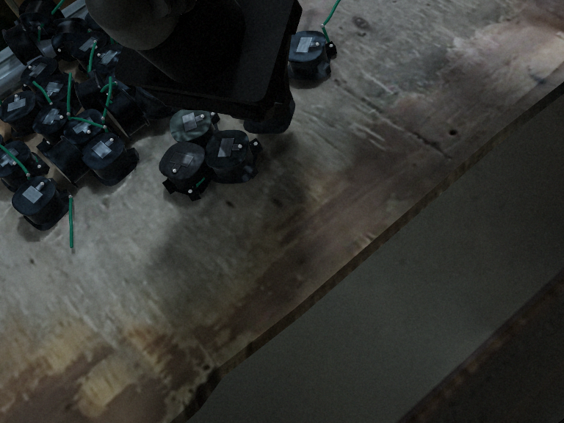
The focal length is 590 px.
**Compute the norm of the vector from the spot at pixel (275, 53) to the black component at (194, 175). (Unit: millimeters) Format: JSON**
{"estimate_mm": 140}

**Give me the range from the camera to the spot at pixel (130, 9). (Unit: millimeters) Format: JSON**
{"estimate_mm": 223}

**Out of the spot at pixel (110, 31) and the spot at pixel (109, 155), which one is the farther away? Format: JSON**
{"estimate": "spot at pixel (109, 155)"}

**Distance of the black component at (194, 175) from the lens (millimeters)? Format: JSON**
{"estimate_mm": 427}

